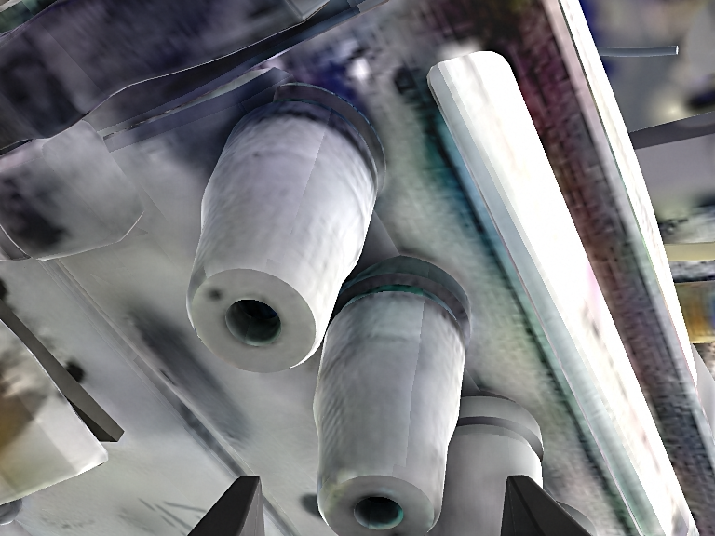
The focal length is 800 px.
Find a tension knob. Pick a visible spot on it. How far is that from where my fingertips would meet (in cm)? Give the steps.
Where the fingertips would meet: pixel (383, 508), depth ≈ 11.5 cm
Tension knob: pixel (365, 374), depth ≈ 11.8 cm
Ahead = object depth - fingertip depth = 11.8 - 11.5 = 0.3 cm
Right of the fingertips ≈ -0.3 cm
Down from the fingertips ≈ -1.9 cm
Total distance = √(ahead² + right² + down²) = √(0.3² + (-0.3)² + (-1.9)²) = 1.9 cm
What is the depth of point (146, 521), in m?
0.227
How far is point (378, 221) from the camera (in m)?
0.132
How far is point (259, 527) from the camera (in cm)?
11.0
